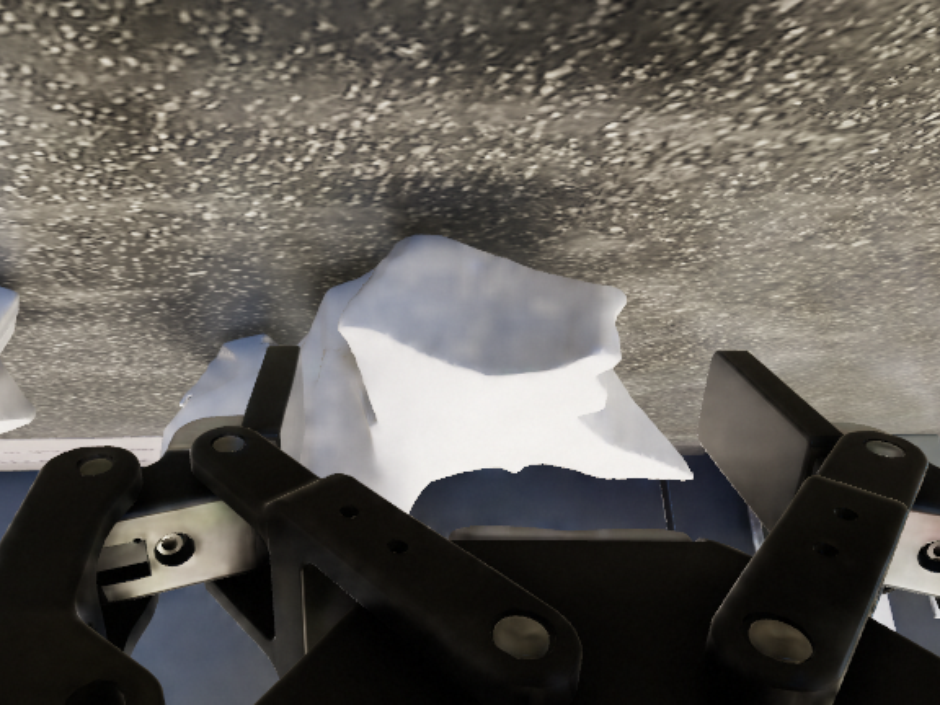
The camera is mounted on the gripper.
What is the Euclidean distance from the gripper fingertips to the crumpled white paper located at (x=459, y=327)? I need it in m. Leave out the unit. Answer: 0.018
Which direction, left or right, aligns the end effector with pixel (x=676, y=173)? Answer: right
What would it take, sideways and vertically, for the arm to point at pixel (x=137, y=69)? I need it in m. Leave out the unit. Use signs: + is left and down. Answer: (0.076, -0.063)
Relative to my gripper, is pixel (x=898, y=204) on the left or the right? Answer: right
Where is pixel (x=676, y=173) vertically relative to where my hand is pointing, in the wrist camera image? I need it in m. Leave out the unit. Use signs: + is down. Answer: -0.033
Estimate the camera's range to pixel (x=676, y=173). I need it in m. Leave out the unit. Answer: 0.209
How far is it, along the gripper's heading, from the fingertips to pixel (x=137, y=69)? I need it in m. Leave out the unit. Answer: 0.008
